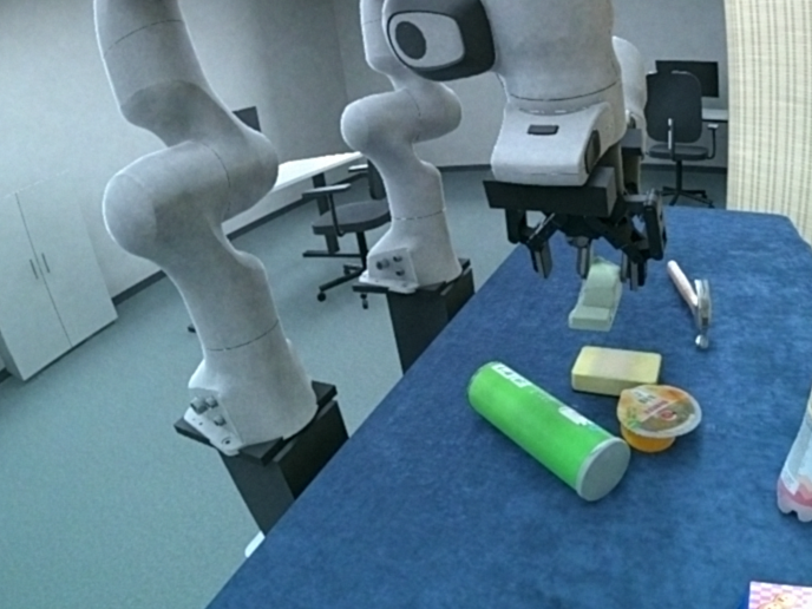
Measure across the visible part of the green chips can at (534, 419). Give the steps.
Real size ≈ 6.4 cm
Edge pixels: (517, 443), (551, 396)
Size in pixels = √((551 - 517)² + (443 - 396)²) = 58 px
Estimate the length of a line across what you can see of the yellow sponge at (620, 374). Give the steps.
Real size ≈ 11.2 cm
Edge pixels: (573, 369), (658, 378)
Size in pixels = √((658 - 573)² + (378 - 369)²) = 85 px
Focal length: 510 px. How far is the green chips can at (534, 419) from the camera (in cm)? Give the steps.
Depth = focal length × real size / size in pixels = 510 × 6.4 / 58 = 56.3 cm
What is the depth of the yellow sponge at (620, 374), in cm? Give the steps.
Depth = focal length × real size / size in pixels = 510 × 11.2 / 85 = 67.2 cm
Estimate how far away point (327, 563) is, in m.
0.46
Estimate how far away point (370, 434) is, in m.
0.64
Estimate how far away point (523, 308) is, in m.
0.90
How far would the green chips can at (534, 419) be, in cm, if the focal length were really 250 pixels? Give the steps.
Depth = focal length × real size / size in pixels = 250 × 6.4 / 58 = 27.6 cm
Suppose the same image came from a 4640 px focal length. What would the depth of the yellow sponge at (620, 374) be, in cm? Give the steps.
Depth = focal length × real size / size in pixels = 4640 × 11.2 / 85 = 611.4 cm
